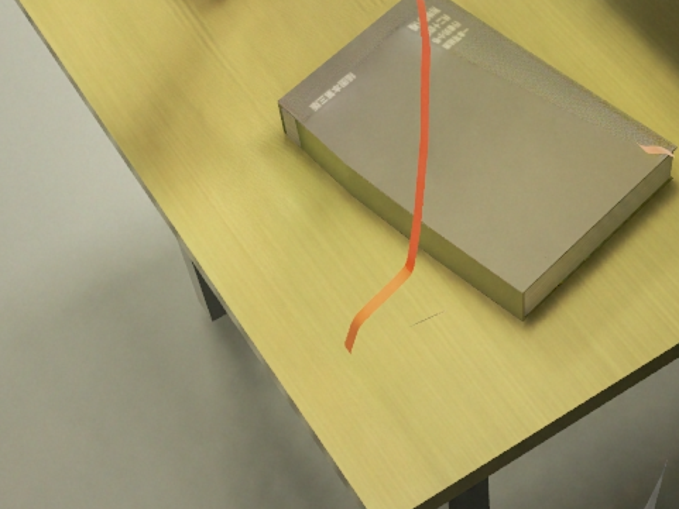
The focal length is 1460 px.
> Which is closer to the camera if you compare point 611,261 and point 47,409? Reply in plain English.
Closer: point 611,261
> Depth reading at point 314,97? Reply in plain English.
Around 115.8cm.
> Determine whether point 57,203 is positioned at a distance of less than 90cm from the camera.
Nope
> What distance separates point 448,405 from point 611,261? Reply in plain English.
About 17.1cm.
